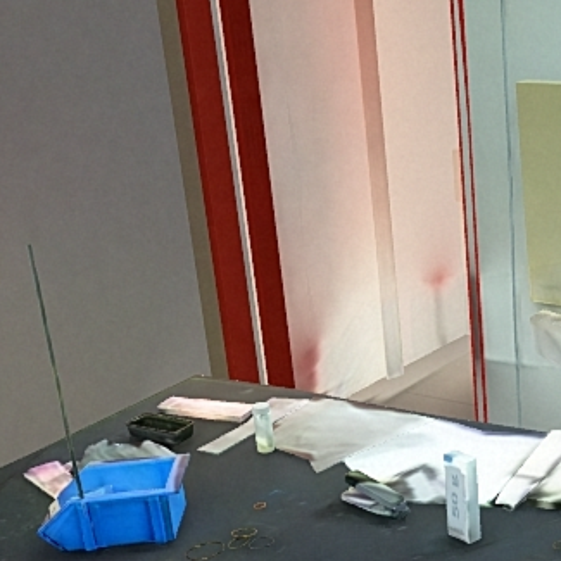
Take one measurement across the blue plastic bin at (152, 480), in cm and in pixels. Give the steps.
True size: about 18.1 cm
Edges: (50, 509), (184, 497)
Size in pixels = sqrt((184 - 50)^2 + (509 - 497)^2) = 135 px
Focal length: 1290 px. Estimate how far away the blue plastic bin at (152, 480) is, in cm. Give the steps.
Depth = focal length * true size / size in pixels = 1290 * 18.1 / 135 = 173.0 cm
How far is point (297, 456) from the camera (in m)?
1.999
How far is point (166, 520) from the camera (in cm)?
174.0
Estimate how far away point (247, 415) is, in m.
2.173
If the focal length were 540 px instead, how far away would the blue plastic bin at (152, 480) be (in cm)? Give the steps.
Depth = focal length * true size / size in pixels = 540 * 18.1 / 135 = 72.4 cm
